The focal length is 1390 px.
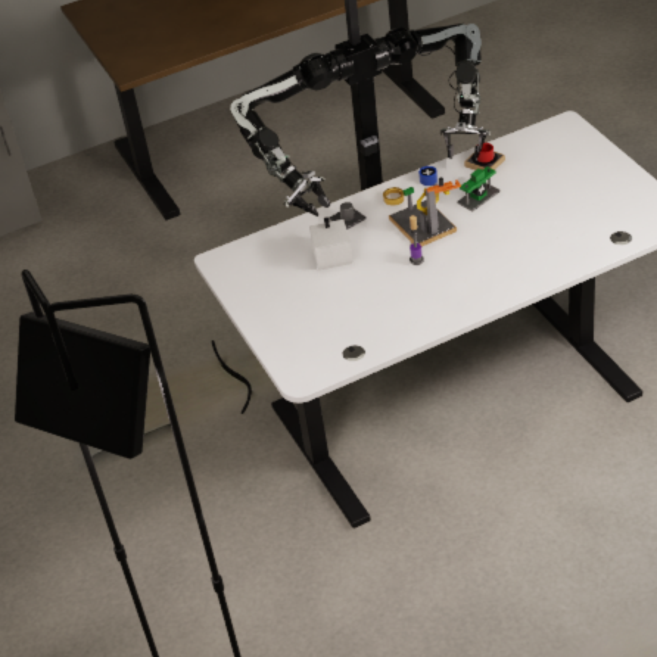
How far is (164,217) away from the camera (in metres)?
5.94

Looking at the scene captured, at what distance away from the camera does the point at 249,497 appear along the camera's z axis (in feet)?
15.60

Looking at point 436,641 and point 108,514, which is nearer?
point 108,514

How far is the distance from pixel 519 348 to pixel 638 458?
673 millimetres

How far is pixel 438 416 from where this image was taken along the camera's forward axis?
493.6 cm

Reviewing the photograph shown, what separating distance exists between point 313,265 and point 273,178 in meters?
1.69

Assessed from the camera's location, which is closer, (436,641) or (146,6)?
(436,641)

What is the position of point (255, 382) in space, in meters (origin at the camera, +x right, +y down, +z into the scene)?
(-0.271, 0.200, 5.163)

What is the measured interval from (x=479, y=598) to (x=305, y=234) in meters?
1.30

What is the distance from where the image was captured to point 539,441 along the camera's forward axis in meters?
4.80

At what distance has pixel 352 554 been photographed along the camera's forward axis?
452.6 centimetres

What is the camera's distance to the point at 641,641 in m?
4.17

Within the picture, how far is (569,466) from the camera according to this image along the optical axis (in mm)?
4700

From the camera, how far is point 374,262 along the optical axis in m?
4.44

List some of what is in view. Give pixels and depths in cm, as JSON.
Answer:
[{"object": "fixture", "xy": [433, 232], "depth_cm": 447.8}]

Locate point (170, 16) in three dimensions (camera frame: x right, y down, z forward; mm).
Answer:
(-653, -1285, 5747)

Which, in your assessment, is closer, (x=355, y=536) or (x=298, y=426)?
(x=355, y=536)

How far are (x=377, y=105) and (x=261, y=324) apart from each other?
2.39m
